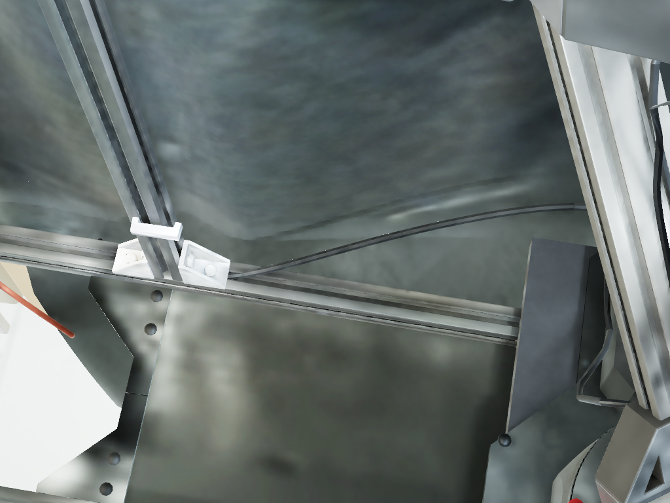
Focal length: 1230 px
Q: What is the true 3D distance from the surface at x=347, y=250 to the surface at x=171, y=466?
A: 17.6 centimetres
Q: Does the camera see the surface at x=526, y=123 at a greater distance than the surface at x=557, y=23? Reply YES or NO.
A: YES
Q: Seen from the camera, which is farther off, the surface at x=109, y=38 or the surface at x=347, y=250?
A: the surface at x=347, y=250
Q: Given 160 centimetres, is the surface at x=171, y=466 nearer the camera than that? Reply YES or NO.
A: YES
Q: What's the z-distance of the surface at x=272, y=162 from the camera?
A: 75.2 centimetres
